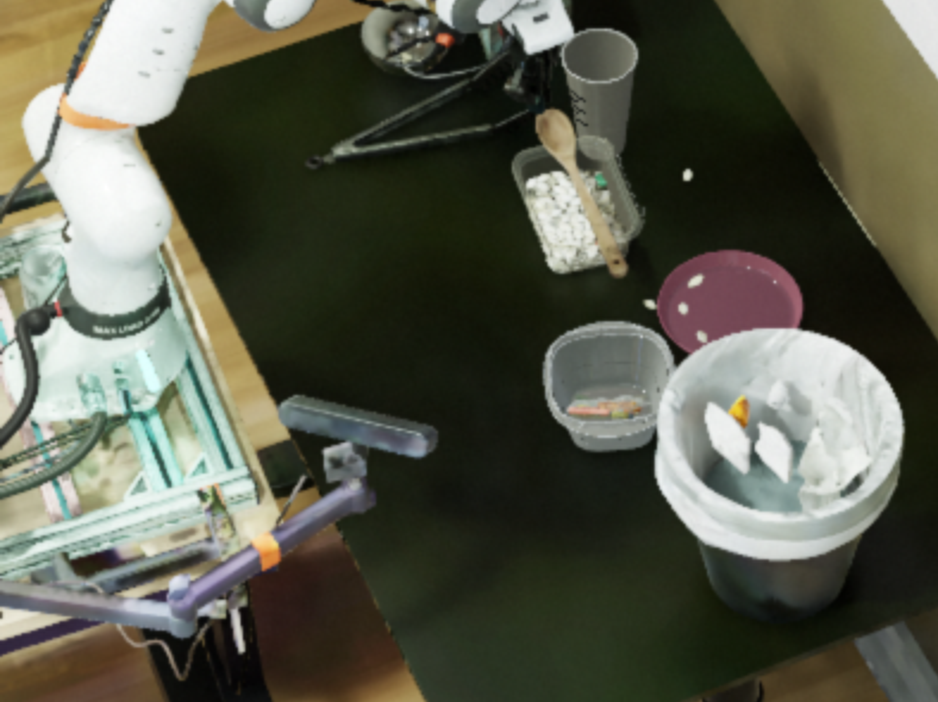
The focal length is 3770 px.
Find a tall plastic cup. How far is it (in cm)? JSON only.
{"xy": [596, 63], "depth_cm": 494.2}
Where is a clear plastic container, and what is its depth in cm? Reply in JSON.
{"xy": [608, 165], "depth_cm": 490.8}
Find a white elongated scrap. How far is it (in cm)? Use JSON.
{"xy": [727, 443], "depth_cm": 435.6}
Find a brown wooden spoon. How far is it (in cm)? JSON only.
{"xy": [553, 134], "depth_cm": 492.2}
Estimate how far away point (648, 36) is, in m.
5.13
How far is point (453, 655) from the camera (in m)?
4.48
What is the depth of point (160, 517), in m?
4.51
